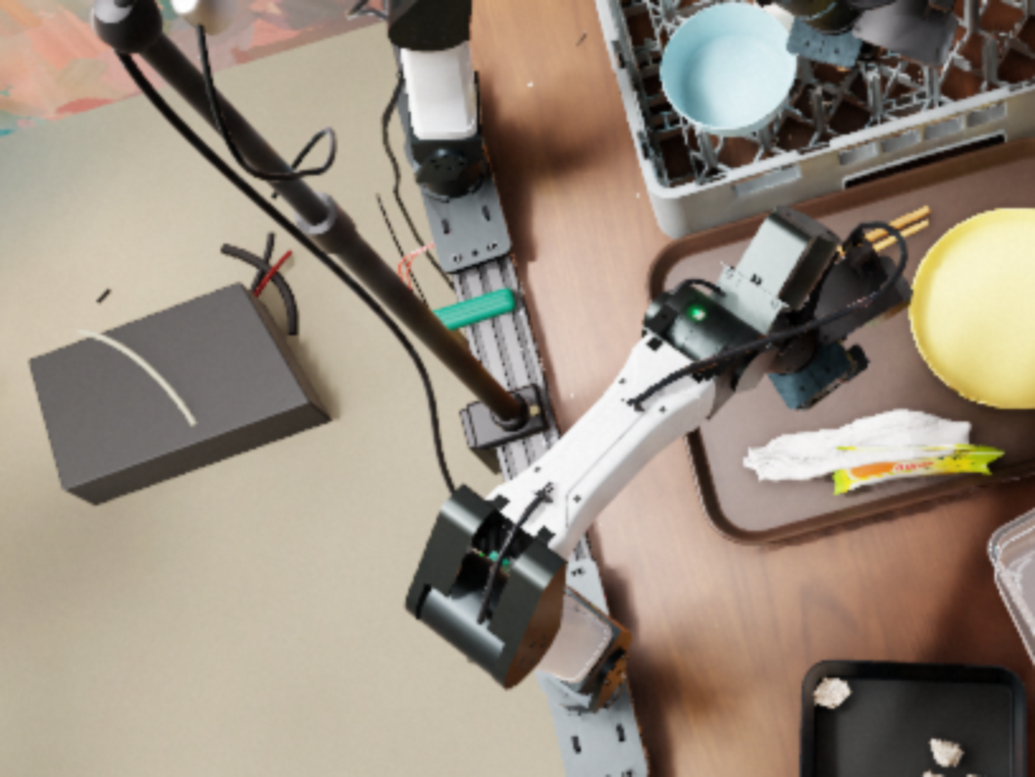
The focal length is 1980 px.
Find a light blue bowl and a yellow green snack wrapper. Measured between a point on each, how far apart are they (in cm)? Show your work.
Light blue bowl: pixel (734, 95), depth ≈ 176.9 cm
Yellow green snack wrapper: pixel (871, 473), depth ≈ 174.2 cm
Offset in the image plane ≈ 35.7 cm
Depth offset = 176.9 - 174.2 = 2.7 cm
Total distance = √(offset in the image plane² + depth offset²) = √(35.7² + 2.7²) = 35.8 cm
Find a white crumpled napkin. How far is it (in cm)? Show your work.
Location: (769, 463)
Opposite edges: (743, 464), (969, 424)
Size in pixels = √((969 - 743)² + (464 - 424)²) = 230 px
True size ≈ 20.1 cm
Distance from the camera = focal length · true size / size in pixels = 1980 · 20.1 / 230 = 173.0 cm
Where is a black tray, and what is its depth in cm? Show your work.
Location: (858, 740)
Opposite edges: (799, 736), (1027, 736)
Size in pixels = 1027 - 799 = 228 px
True size ≈ 18.7 cm
Distance from the camera = focal length · true size / size in pixels = 1980 · 18.7 / 228 = 162.4 cm
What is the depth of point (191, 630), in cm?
264.7
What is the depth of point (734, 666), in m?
1.734
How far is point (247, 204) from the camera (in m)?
2.797
